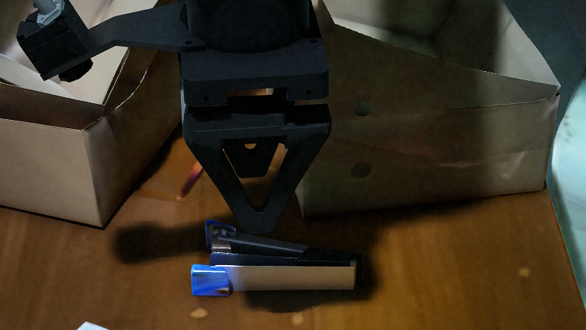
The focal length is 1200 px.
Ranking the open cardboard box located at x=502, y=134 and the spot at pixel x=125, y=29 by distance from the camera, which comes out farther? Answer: The open cardboard box located at x=502, y=134
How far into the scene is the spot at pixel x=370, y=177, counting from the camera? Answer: 712 millimetres
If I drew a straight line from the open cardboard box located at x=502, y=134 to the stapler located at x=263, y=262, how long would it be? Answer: 161 millimetres
